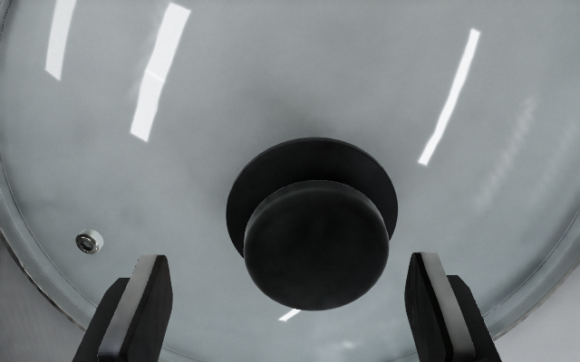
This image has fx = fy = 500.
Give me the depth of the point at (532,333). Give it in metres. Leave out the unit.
0.250
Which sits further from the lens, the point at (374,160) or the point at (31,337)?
point at (31,337)
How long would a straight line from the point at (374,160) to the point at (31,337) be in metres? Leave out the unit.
0.190
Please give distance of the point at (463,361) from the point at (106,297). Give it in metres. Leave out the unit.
0.088
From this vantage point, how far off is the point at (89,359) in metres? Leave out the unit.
0.112
